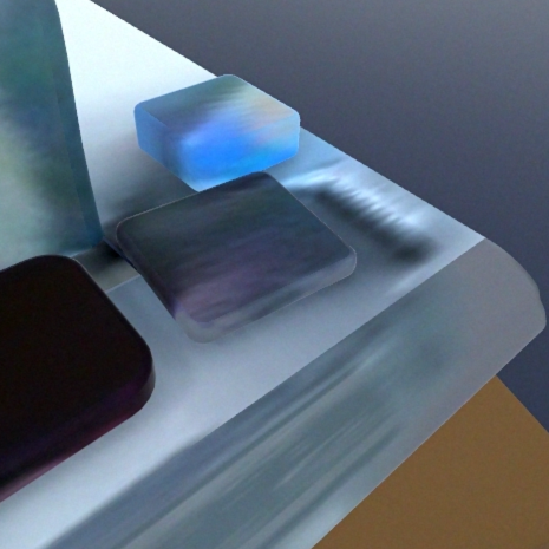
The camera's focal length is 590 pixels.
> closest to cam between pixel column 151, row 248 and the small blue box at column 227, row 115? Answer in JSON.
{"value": "pixel column 151, row 248"}
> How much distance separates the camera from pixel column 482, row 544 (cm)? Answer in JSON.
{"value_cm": 56.8}
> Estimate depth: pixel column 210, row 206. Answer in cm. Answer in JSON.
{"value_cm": 27.3}
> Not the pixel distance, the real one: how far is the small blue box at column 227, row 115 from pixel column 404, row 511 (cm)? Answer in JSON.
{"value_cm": 46.3}
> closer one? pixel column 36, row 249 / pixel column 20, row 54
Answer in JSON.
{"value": "pixel column 20, row 54"}
